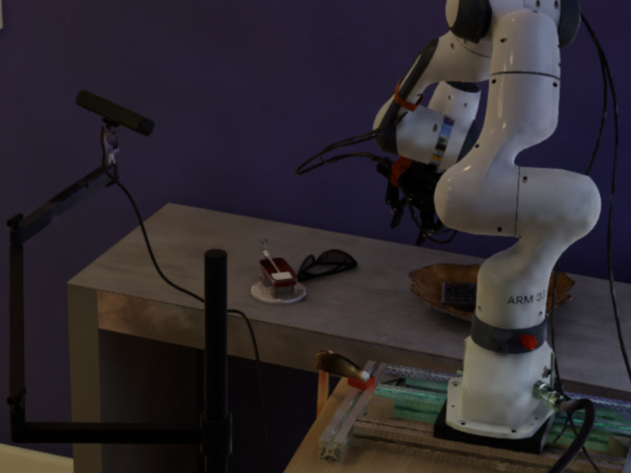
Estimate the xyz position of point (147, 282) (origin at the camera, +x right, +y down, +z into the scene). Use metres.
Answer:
(-0.323, 0.088, 3.860)

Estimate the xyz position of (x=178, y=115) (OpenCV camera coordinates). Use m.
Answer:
(-0.283, -0.250, 4.151)

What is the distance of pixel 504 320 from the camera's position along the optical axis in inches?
123.96

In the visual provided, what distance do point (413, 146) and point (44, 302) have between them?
1229mm

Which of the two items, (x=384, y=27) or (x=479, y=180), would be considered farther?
(x=384, y=27)

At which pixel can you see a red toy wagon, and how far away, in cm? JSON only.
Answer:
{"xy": [266, 268], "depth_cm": 380.8}

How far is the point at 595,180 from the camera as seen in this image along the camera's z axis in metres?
3.879

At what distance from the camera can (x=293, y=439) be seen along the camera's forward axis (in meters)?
4.349

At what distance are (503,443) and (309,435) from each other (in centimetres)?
32.0

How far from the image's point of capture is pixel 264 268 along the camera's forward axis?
381.8cm

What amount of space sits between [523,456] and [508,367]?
140 mm

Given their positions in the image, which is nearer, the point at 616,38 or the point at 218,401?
the point at 218,401

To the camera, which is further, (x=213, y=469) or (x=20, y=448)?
(x=20, y=448)

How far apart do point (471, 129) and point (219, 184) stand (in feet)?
2.594

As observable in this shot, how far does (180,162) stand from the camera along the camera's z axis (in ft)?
13.749

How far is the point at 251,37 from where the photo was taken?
4025 millimetres

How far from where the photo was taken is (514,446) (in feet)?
10.250

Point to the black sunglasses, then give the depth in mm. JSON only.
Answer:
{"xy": [309, 262], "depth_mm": 3921}

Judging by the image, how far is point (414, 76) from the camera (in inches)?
135.66
